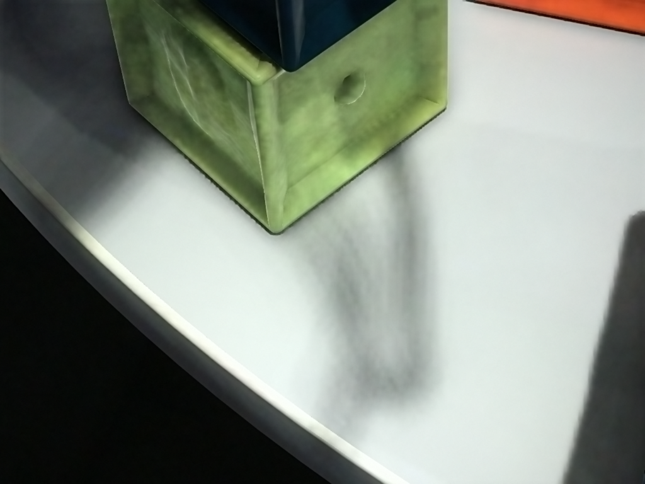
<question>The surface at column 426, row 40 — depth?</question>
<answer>40.3 centimetres.</answer>
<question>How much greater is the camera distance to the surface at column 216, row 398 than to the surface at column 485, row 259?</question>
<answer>83.9 centimetres.</answer>
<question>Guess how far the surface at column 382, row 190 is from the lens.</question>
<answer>41.3 centimetres.</answer>
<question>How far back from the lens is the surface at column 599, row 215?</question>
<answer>40.6 centimetres.</answer>
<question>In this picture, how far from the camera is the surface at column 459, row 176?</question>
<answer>41.4 centimetres.</answer>
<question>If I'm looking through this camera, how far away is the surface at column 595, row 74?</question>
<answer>42.9 centimetres.</answer>
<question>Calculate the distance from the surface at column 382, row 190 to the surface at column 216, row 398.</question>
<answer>84.0 centimetres.</answer>
